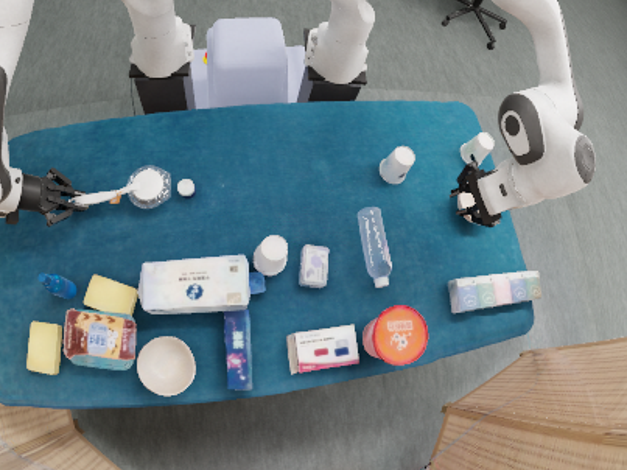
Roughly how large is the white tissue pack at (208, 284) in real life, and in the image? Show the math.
True size ~ 26.4 cm
Opposite edges: (138, 288), (264, 281)
Apparent size = sqrt((264 - 138)**2 + (288 - 281)**2) = 126 px
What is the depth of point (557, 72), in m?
0.50
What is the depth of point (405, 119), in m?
1.04
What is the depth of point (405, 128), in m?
1.03
